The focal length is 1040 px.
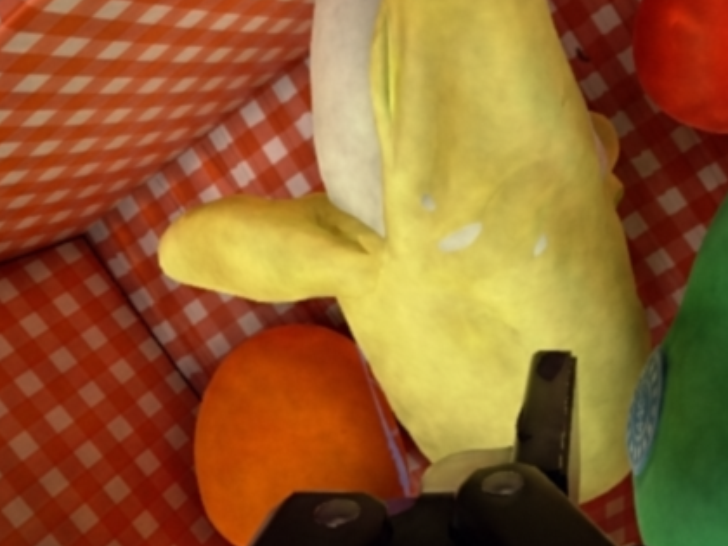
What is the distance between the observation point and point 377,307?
0.187m

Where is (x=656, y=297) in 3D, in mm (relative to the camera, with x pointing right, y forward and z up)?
(69, 237, -6)

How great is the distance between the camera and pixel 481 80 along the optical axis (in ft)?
0.493

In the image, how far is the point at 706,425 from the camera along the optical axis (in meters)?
0.147

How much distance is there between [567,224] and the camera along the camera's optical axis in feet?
0.554

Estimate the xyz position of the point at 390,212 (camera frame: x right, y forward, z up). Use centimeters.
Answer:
(0.5, 17.2, 1.0)

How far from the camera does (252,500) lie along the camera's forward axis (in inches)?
9.10

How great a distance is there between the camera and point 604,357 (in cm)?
18.7

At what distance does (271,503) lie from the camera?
9.01 inches

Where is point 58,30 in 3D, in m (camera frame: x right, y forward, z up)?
(-0.048, 0.172, 0.039)

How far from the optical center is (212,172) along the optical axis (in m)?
0.264

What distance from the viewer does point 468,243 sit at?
16.8cm
